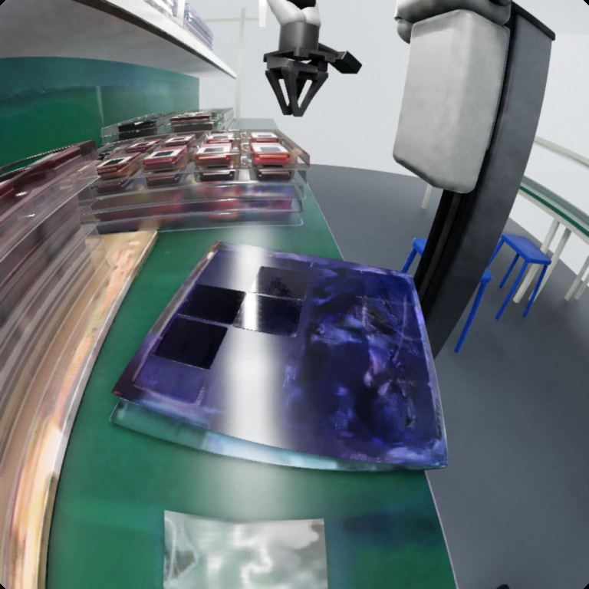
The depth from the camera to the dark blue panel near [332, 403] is 20.2 cm.
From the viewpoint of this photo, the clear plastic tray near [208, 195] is 39.0 cm away.
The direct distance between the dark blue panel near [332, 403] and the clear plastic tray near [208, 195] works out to 33.4 cm.
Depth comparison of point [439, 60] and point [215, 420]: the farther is point [439, 60].
